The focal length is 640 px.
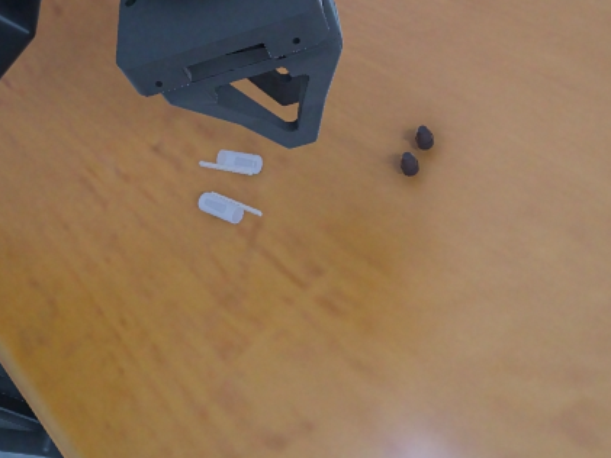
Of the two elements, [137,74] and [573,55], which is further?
[573,55]

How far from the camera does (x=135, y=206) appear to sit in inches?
14.66

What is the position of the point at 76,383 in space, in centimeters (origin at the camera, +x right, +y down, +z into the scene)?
(-11.6, 7.8, 32.6)

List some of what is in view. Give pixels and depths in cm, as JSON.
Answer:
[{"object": "translucent pen cap", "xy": [231, 212], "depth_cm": 33.8}]

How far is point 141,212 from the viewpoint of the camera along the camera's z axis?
36.9cm

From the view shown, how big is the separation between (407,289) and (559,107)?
122 mm

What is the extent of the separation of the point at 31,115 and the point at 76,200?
0.09m

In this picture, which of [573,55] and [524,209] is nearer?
[524,209]

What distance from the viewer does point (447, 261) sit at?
301mm

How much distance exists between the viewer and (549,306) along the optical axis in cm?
27.8

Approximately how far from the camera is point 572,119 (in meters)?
0.32

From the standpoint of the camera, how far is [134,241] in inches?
14.18

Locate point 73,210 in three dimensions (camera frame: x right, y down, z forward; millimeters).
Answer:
(-139, -11, 385)

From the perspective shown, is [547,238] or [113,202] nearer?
[547,238]

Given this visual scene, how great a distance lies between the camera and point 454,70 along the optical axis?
35.4 centimetres

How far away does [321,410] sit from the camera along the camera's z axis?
0.28 metres

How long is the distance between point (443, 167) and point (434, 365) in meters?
0.10

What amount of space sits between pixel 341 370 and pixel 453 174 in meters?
0.11
